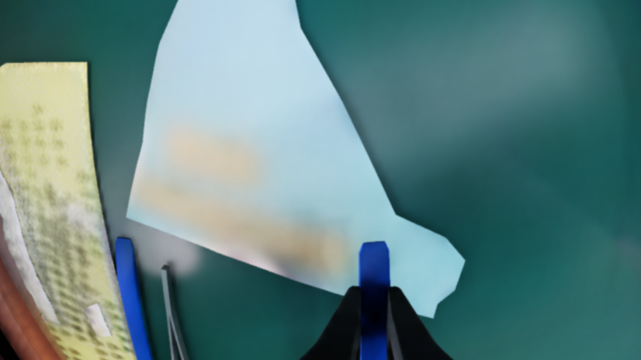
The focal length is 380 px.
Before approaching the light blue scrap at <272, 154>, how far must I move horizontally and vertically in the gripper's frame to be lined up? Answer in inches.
Go 1.2 in to the left and 1.4 in up.
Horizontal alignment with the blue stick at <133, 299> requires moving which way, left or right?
Left, judging by the image.
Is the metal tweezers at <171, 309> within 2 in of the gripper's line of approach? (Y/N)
N
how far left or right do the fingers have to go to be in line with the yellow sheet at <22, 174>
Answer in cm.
14.2 cm to the left, roughly.
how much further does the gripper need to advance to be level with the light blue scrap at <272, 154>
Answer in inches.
I'd say 0.9 in.
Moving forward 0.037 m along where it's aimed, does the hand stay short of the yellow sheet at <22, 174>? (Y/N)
N
